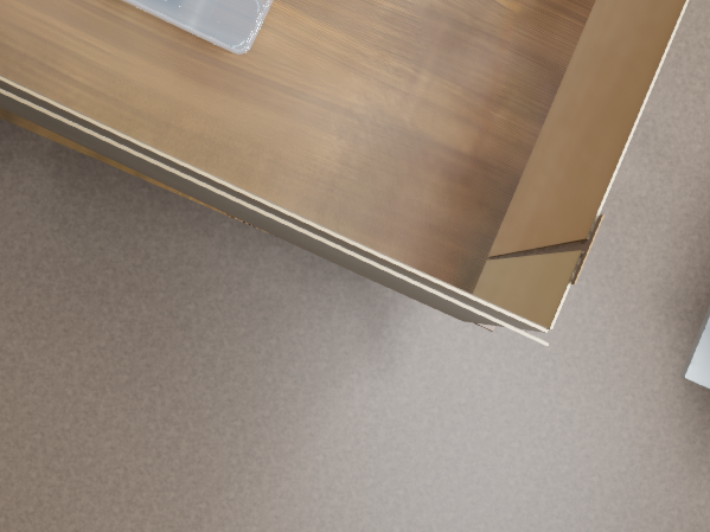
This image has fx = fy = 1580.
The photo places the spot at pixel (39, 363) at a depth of 352 cm.
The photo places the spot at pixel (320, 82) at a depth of 284 cm.
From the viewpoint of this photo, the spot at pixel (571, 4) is 288 cm away.
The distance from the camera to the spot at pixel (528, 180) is 278 cm.
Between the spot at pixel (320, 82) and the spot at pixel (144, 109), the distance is 32 cm.
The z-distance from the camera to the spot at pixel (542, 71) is 287 cm.
